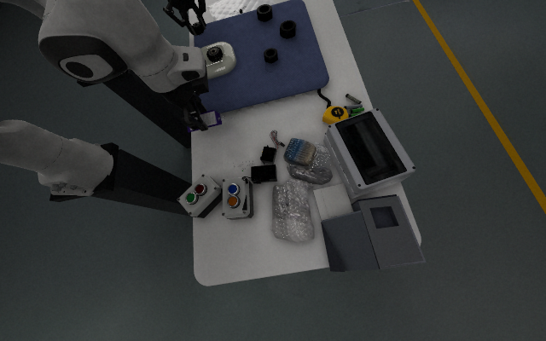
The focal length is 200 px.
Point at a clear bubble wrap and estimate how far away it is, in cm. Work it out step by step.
Pixel: (295, 229)
Opposite edges: (293, 179), (293, 241)
Size in the image = 241 − 179 = 62 px
Physical size ≈ 16.1 cm
Depth = focal length × physical size / size in the image = 200 × 16.1 / 62 = 51.9 cm
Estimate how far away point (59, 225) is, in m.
1.432
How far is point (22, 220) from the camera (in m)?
1.489
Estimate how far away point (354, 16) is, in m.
1.686
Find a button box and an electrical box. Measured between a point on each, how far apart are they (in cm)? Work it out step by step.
Button box: pixel (236, 195), depth ≈ 50.1 cm
Electrical box: pixel (373, 145), depth ≈ 47.8 cm
Gap in the image plane ≈ 35.5 cm
Depth gap = 50.1 − 47.8 = 2.3 cm
Distance = √(gap in the image plane² + depth gap²) = √(35.5² + 2.3²) = 35.6 cm
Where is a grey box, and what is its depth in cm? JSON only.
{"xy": [379, 244], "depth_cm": 42.1}
